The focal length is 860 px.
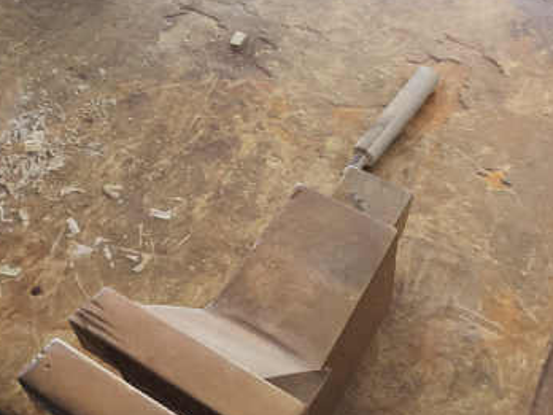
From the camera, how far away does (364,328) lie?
1.591 feet

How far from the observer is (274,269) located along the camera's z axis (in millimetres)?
464

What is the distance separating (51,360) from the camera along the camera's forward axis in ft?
1.222

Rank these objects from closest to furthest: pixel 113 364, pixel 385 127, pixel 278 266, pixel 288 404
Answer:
pixel 288 404 < pixel 113 364 < pixel 278 266 < pixel 385 127

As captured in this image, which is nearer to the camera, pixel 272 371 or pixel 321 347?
pixel 272 371

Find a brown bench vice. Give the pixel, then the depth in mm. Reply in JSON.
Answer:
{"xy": [328, 312], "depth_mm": 446}

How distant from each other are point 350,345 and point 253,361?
88 millimetres

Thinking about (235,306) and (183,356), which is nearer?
(183,356)

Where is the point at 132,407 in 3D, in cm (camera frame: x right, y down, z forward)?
(-5.9, 8.2, 35.8)

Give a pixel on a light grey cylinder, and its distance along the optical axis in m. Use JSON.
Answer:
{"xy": [420, 83], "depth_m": 0.629}

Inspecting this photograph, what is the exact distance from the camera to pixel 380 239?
0.471 meters

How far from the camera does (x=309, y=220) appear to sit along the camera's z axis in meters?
0.482

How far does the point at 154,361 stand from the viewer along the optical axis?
370 mm

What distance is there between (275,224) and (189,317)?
0.278 ft

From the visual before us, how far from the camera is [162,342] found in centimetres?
37.5

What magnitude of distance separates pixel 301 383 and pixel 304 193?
12.1 cm

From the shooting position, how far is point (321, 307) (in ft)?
1.470

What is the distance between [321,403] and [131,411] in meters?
0.130

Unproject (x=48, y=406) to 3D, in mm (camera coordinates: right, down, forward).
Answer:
(-95, 84, 369)
